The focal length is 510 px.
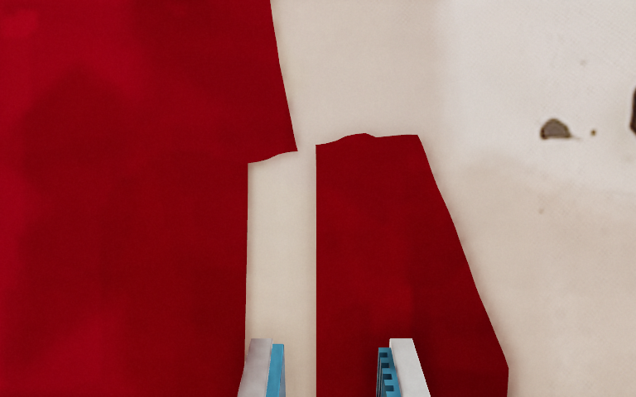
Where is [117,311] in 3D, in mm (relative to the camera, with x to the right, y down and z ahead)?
(-69, 39, 175)

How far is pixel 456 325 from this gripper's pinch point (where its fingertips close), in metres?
0.053

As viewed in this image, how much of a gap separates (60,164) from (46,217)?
0.019 meters

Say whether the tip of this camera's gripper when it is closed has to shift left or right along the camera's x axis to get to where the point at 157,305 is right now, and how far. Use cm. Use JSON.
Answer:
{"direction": "left", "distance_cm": 5.8}

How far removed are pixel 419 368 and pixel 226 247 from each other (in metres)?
0.081

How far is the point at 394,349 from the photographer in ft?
0.430

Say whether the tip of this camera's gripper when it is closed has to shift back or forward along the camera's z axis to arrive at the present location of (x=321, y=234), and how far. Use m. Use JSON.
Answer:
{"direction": "forward", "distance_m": 0.038}

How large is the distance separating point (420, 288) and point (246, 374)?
73 millimetres

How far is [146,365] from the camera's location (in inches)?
6.77

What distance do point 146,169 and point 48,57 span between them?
57mm

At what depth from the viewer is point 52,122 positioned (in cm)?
18.5

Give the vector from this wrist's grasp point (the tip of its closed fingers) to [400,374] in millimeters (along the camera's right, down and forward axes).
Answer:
(16, -6, -17)

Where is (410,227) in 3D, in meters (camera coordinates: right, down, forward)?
(0.032, 0.010, 0.176)

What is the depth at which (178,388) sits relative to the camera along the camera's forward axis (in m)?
0.171

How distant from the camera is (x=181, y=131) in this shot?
184 millimetres

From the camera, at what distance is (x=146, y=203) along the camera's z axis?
180mm

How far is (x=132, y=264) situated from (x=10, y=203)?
0.049 meters

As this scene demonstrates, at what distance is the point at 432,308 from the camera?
17.1 cm

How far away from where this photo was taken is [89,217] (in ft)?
0.590

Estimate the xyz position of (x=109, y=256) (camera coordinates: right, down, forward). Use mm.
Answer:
(-72, 20, 178)

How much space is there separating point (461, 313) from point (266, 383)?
78 mm

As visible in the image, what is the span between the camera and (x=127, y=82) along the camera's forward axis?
18.7cm
